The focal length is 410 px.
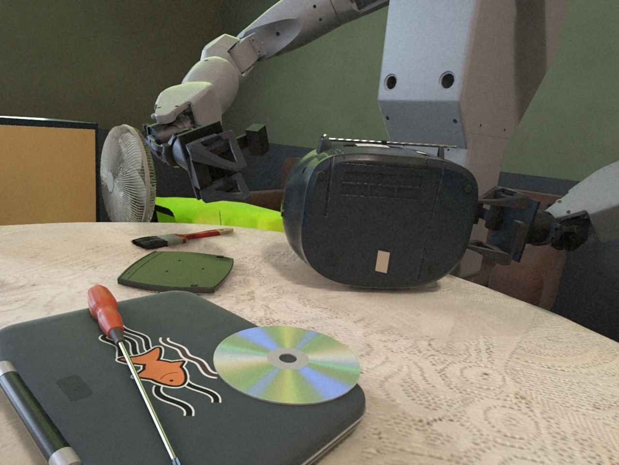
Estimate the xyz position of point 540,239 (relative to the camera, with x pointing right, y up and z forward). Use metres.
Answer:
(0.380, -0.011, 0.674)

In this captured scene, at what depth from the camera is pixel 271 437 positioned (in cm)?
24.8

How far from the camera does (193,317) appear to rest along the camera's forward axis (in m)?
0.396

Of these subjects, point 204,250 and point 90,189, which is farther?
point 90,189

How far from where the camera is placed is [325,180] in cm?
52.5

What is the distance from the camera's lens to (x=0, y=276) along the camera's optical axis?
1.743ft

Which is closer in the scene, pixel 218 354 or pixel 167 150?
pixel 218 354

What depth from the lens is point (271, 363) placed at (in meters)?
0.327

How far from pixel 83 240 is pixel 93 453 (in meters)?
0.567

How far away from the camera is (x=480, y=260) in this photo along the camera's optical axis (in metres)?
0.898

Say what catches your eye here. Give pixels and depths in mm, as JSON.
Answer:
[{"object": "black cd player", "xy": [326, 220], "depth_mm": 542}, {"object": "red handled screwdriver", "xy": [106, 312], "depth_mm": 345}, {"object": "red handled paint brush", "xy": [163, 241], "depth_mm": 702}, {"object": "cd disc", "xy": [237, 364], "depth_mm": 319}]

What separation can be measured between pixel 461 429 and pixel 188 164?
0.456 meters

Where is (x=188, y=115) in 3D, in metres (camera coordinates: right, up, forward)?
(-0.211, 0.204, 0.715)

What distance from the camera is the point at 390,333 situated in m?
0.476

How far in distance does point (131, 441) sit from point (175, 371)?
0.073m

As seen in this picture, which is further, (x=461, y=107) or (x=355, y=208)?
(x=461, y=107)

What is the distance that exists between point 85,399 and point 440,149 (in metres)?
0.543

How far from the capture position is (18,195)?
5.598 ft
